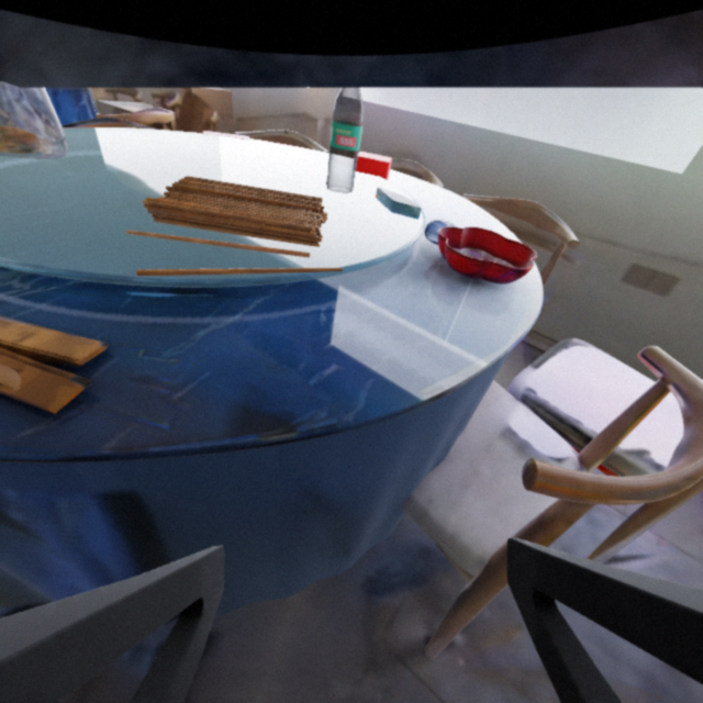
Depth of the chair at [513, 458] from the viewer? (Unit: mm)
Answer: Somewhere near 703 mm.
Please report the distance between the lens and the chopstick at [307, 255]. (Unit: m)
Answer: 0.479 m, roughly.
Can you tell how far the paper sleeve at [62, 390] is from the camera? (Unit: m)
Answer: Approximately 0.273 m.
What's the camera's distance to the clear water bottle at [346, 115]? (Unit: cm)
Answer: It's about 67.3 cm away.
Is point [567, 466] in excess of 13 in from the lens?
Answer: yes
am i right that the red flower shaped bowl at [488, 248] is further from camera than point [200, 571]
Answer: yes
